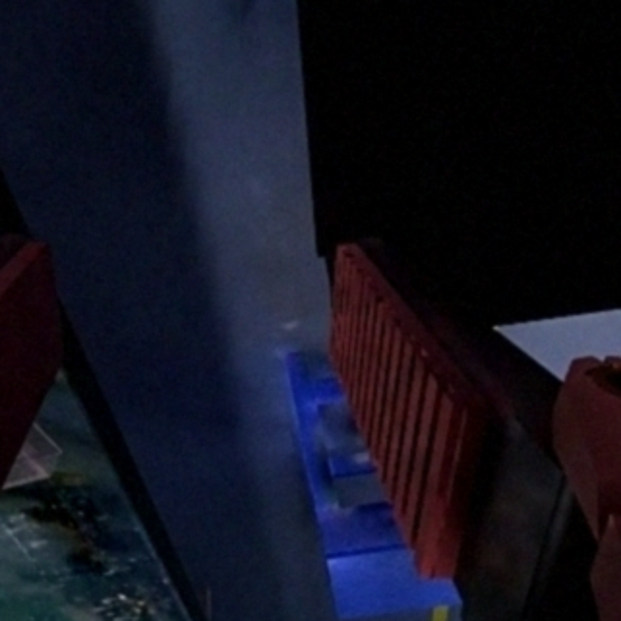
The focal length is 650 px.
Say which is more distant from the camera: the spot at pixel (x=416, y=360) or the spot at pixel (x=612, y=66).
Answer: The spot at pixel (x=612, y=66).
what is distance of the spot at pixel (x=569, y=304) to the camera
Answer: 807 mm.
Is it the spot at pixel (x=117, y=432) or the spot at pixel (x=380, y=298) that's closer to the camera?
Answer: The spot at pixel (x=380, y=298).
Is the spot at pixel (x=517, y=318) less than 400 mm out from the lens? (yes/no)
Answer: No.
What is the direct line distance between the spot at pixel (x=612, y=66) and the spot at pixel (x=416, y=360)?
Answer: 555 mm.
